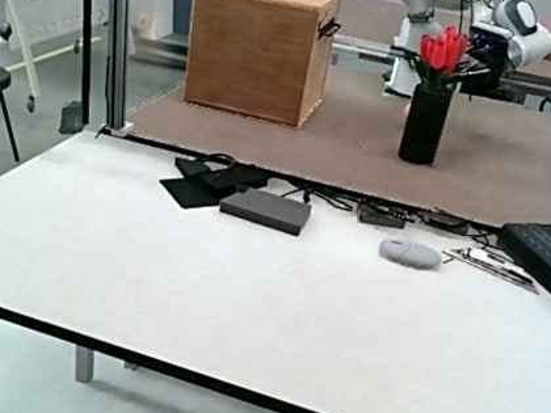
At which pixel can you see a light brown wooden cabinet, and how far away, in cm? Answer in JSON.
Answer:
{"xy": [251, 50], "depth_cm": 194.9}

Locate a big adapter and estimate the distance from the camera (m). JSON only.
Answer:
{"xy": [218, 190], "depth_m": 1.493}

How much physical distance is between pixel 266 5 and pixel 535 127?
102.6 centimetres

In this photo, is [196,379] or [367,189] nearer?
[196,379]

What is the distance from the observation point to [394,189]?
1704mm

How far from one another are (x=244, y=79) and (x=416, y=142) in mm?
510

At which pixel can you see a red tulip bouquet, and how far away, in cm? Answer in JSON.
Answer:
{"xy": [438, 66], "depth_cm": 173.7}

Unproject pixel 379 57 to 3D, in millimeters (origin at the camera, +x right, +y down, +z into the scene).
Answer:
(477, -686, 3312)

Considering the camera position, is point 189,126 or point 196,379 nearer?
point 196,379

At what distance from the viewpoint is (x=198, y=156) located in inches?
67.31

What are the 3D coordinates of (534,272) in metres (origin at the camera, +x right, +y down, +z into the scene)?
(0.505, 0.129, 1.386)

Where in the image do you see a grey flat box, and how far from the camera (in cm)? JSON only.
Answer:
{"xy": [266, 213], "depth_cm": 141.7}

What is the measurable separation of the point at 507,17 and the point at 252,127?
716 millimetres

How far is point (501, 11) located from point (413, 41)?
0.52 metres

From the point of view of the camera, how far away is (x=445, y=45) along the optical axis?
1719 mm

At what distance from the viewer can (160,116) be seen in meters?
1.94

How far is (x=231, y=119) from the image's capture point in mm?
1991

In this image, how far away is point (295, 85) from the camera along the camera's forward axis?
1.95 m

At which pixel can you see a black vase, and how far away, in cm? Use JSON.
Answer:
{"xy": [429, 100], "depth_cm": 179.6}

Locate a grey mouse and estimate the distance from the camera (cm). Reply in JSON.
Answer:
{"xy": [412, 253], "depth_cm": 135.9}

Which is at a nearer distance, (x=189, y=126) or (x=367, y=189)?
(x=367, y=189)

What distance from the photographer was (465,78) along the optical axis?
1790 mm

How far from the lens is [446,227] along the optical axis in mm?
1496
